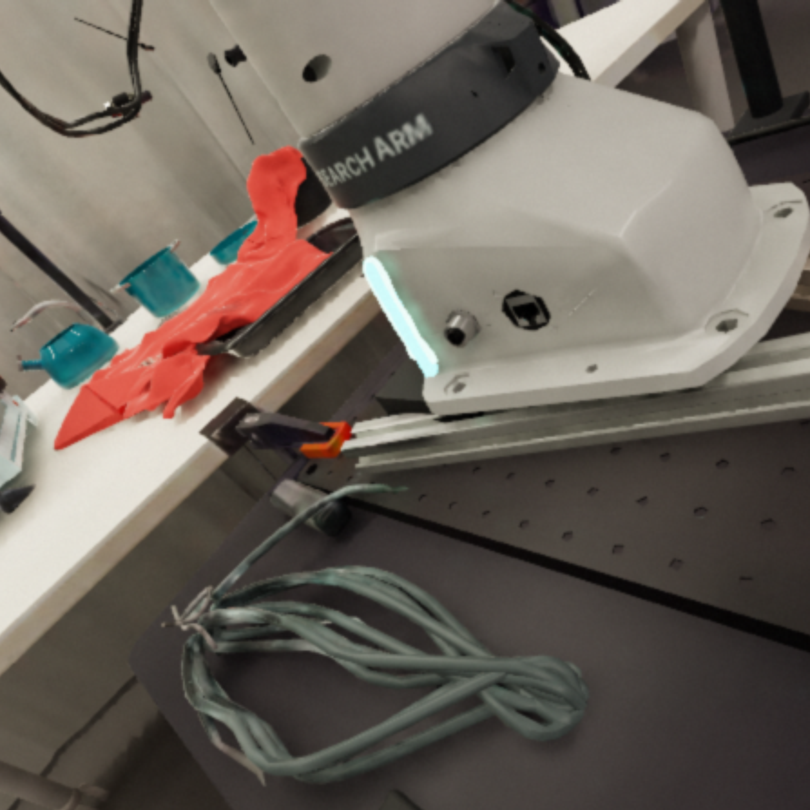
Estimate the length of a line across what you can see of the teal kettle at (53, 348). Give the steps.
Real size ≈ 13.7 cm
Opposite edges: (31, 371), (89, 313)
Size in pixels = √((89 − 31)² + (371 − 313)²) = 82 px
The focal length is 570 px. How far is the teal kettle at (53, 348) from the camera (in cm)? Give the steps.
Depth = focal length × real size ÷ size in pixels = 570 × 13.7 ÷ 82 = 95.2 cm
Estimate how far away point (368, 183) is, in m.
0.257
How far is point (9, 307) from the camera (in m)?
1.233
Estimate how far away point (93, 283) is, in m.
1.302
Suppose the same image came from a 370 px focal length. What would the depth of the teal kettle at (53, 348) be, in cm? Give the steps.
Depth = focal length × real size ÷ size in pixels = 370 × 13.7 ÷ 82 = 61.8 cm
